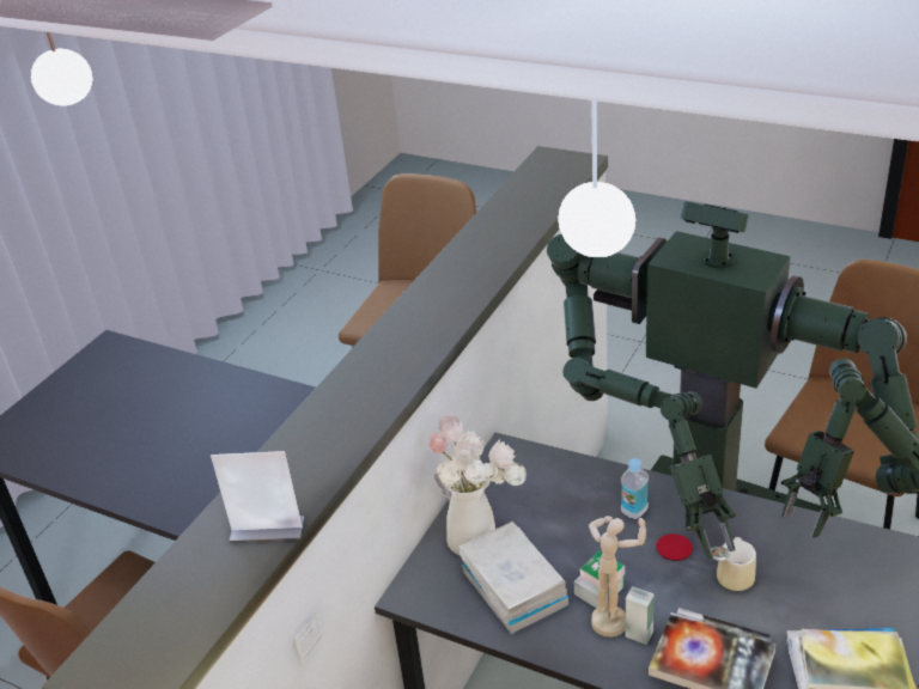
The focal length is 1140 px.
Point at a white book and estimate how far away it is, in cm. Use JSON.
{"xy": [499, 555], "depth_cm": 272.2}
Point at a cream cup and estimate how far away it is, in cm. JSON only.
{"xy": [742, 573], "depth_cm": 264.5}
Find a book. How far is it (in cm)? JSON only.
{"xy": [726, 654], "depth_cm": 247.5}
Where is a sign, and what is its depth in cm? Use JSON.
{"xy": [260, 504], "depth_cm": 231.4}
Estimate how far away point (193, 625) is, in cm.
216.8
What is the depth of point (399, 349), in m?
2.840
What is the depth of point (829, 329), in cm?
264.2
